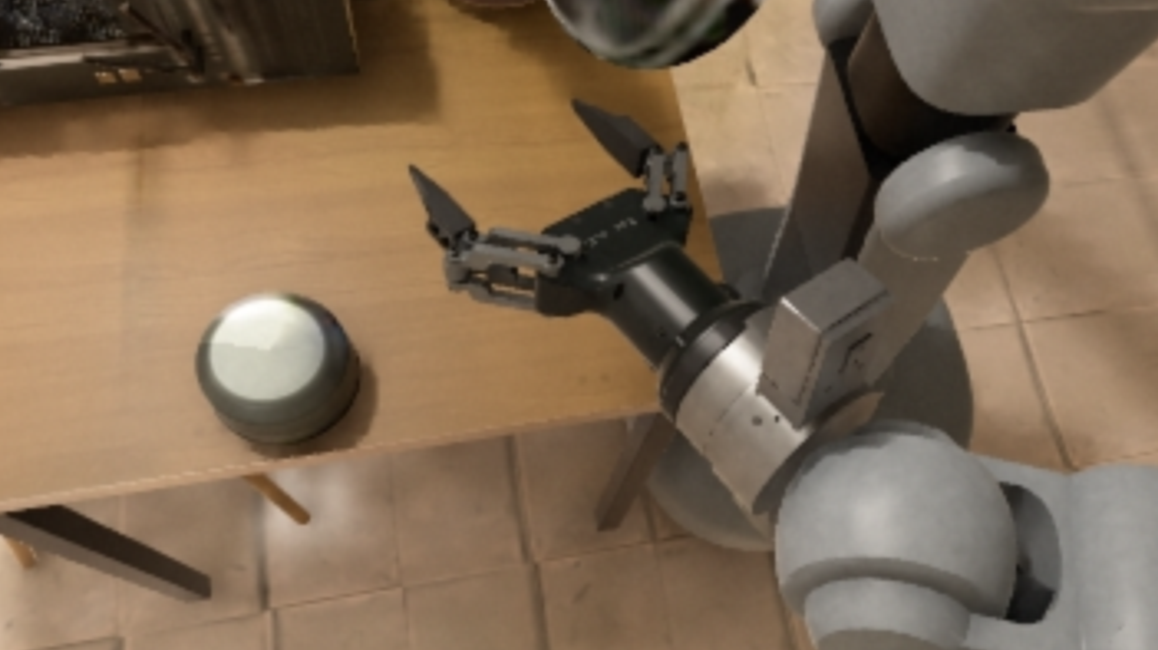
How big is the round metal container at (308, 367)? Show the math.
Real span: about 12.3 cm
Edges: (244, 300), (313, 438)
Span in pixels = sqrt((313 - 244)^2 + (438 - 300)^2) = 154 px
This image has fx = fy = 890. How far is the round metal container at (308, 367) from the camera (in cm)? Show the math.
Depth = focal length * real span / span in pixels = 890 * 12.3 / 154 = 71.1 cm
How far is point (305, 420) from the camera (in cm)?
70.9
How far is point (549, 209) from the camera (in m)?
0.858
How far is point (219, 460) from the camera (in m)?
0.725
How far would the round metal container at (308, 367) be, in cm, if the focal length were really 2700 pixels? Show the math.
Depth = focal length * real span / span in pixels = 2700 * 12.3 / 154 = 215.6 cm
